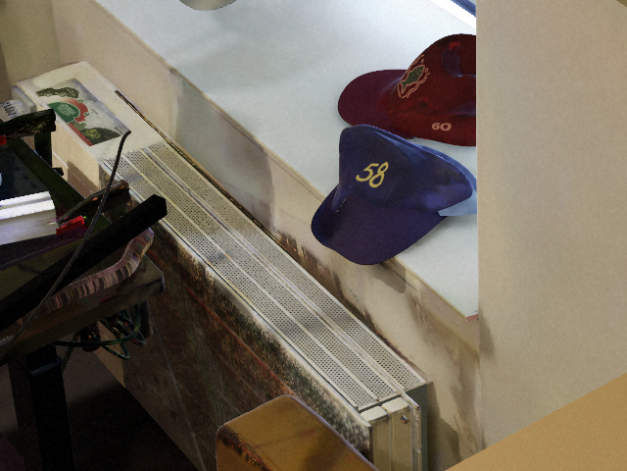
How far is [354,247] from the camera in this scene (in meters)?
2.72

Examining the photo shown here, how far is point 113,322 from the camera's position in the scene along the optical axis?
282.2 centimetres

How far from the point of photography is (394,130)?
2.96 metres

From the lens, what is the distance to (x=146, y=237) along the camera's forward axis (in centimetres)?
278.2

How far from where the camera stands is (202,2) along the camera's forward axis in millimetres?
3161

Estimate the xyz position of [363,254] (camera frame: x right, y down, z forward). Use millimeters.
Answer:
(65, 25, 2714)

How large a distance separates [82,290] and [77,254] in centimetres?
43.8

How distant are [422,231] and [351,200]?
0.11 metres

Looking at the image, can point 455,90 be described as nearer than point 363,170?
No

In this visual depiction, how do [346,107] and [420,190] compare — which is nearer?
[420,190]

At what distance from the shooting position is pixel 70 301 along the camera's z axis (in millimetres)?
2703

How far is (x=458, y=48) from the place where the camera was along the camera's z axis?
3.00 meters

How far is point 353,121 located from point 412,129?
9.1 cm

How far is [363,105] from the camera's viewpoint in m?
3.02

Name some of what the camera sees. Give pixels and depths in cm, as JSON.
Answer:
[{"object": "dark blue cap", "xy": [381, 176], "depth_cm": 274.8}]

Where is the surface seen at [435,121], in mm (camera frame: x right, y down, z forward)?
(170, -159, 2934)

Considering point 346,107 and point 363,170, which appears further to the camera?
point 346,107

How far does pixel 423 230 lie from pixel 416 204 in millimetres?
34
